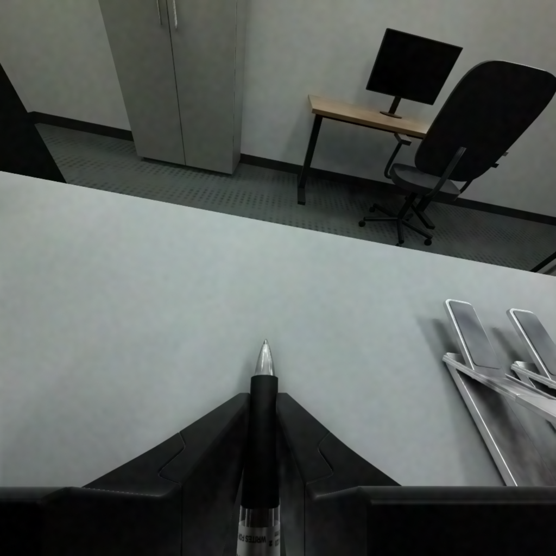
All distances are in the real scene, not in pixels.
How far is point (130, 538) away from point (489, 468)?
0.464ft

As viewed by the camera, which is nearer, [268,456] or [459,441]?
[268,456]

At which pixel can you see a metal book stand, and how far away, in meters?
(490, 390), 0.117 meters

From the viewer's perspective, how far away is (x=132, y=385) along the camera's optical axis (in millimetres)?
97

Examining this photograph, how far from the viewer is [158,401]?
94mm

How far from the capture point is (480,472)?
9.6 centimetres

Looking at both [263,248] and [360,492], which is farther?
[263,248]

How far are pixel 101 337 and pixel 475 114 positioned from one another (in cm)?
185.9

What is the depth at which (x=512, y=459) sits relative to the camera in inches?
3.78

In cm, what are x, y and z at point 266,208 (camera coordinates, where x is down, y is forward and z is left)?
(-60.6, 194.6, 10.1)

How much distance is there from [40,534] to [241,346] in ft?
0.334

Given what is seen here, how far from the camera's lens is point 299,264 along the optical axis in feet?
0.561

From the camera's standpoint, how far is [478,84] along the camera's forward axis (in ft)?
3.736

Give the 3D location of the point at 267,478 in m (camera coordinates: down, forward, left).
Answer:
(0.061, 0.068, 0.003)

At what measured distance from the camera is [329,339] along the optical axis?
130 mm

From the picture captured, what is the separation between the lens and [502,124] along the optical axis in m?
1.228

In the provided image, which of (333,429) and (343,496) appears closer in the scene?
(343,496)

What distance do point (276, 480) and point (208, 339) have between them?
2.64 inches
